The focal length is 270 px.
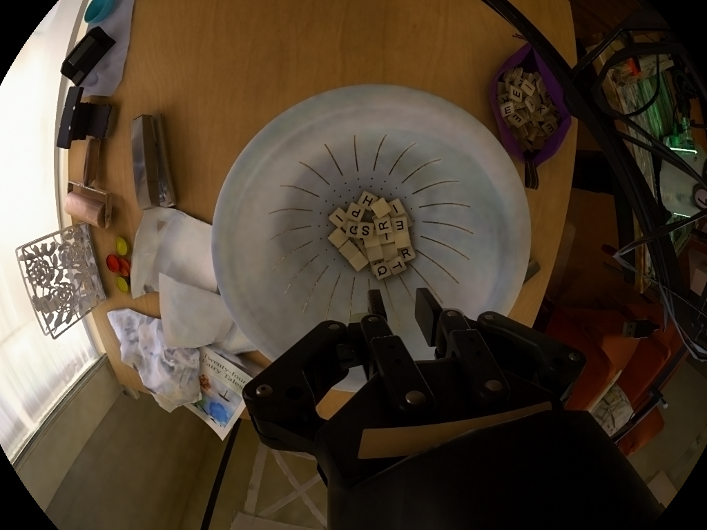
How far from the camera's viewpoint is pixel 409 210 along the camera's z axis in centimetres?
33.1

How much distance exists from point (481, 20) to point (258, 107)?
34.1cm

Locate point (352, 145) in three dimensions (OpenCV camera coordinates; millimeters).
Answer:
(-1, -122, 263)

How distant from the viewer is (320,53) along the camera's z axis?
0.271 m

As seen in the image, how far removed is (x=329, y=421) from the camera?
0.231 feet

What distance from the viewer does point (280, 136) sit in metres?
0.167

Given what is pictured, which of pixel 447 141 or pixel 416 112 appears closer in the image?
pixel 416 112

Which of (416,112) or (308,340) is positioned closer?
(308,340)

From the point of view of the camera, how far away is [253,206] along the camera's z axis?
204 mm

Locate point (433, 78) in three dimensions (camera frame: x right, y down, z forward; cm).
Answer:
(10.3, -24.1, 28.5)

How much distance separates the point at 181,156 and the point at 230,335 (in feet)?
0.931

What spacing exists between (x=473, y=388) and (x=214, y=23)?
1.550 feet

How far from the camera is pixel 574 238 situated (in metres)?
1.157

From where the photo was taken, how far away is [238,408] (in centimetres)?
41.2

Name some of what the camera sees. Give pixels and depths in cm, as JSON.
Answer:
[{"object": "silver floral napkin holder", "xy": [54, 306], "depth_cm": 24.2}, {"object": "white colander bowl", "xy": [257, 189], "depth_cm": 19.4}, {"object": "grey stapler", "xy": [155, 167], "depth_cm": 28.4}, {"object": "paper towel", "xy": [197, 318], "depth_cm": 36.2}, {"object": "white crumpled paper", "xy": [163, 368], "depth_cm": 37.4}]

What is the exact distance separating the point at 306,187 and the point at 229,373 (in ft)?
1.058

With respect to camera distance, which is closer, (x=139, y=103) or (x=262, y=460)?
(x=139, y=103)

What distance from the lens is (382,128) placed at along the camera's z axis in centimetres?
20.5
